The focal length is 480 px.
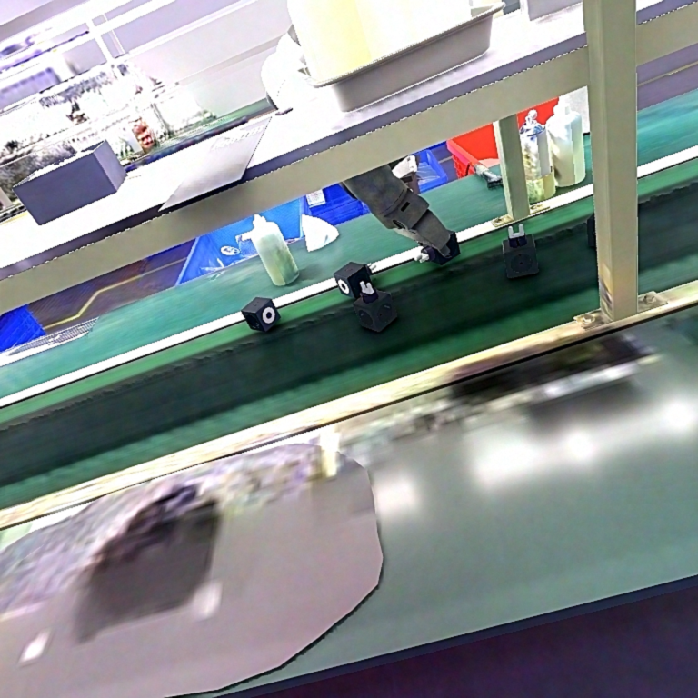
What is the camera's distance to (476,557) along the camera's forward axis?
0.543 meters

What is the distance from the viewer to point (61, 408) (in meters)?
1.169

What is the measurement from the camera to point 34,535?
2.728 feet

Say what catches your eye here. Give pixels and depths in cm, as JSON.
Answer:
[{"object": "dark open box", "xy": [54, 196], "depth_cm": 79.9}, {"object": "thin rectangular sheet", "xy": [218, 168], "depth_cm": 65.9}, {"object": "metal tray", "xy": [399, 72], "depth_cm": 62.4}, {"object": "cream upright post", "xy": [508, 159], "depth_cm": 102.4}, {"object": "black cube", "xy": [515, 248], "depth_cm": 90.9}]

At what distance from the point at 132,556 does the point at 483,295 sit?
2.420 ft

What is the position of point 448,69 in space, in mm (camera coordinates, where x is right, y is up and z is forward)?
(132, 371, 642)

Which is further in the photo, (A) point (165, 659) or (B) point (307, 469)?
(B) point (307, 469)

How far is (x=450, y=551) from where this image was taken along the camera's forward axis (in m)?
0.559

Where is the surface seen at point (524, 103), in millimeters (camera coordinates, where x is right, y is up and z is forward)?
(212, 297, 585)

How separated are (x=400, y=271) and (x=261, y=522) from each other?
0.657 m

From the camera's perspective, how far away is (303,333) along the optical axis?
105.4cm

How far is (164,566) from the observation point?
2.210 ft

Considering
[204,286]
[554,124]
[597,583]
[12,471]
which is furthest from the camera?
[204,286]

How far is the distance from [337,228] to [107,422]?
0.831 m

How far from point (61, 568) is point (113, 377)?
553 mm

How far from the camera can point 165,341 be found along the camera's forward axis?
124.9 cm

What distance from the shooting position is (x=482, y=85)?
0.573 meters

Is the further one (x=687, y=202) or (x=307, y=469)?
(x=687, y=202)
